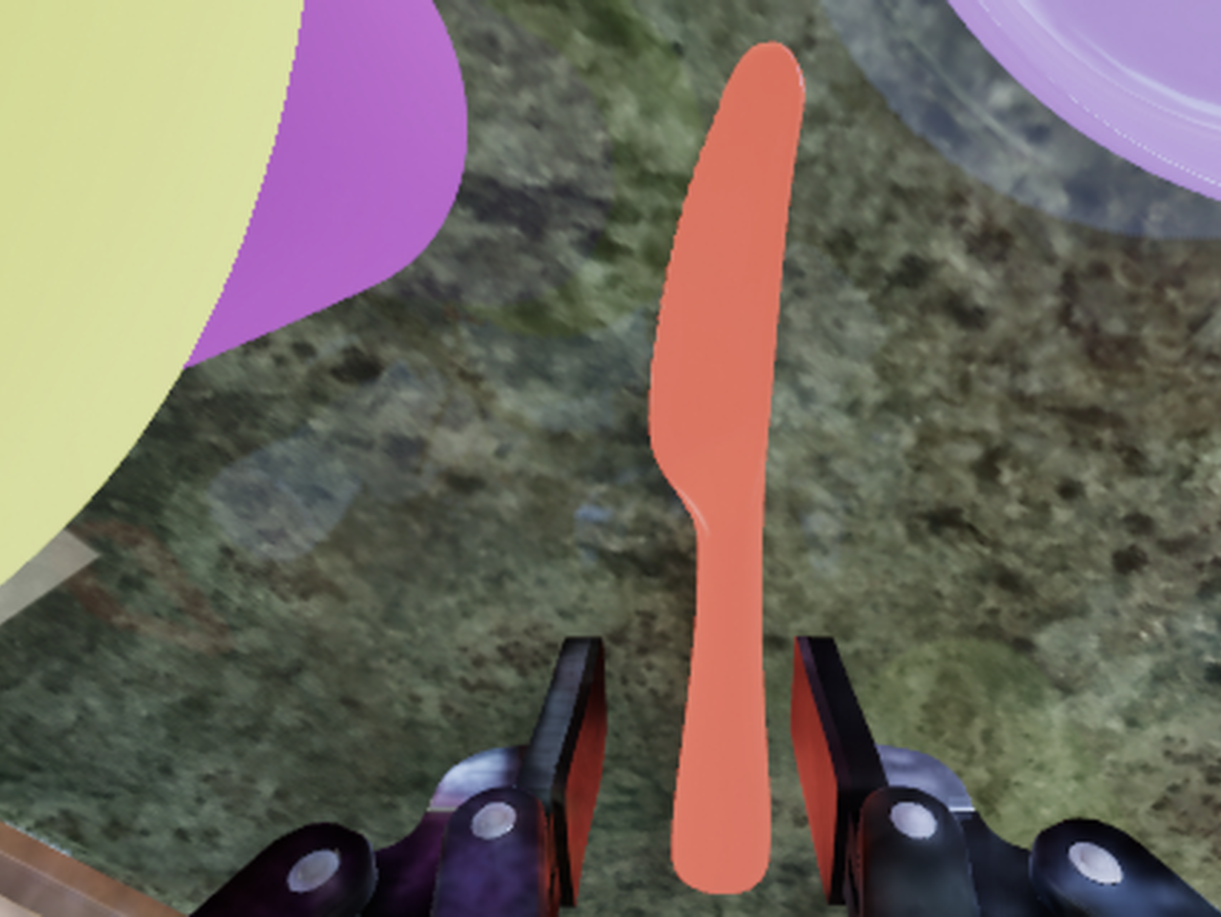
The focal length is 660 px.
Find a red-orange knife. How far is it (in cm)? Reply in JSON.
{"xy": [720, 422], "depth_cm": 12.1}
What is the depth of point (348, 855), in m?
0.075
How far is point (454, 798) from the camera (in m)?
0.089
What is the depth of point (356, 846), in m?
0.076
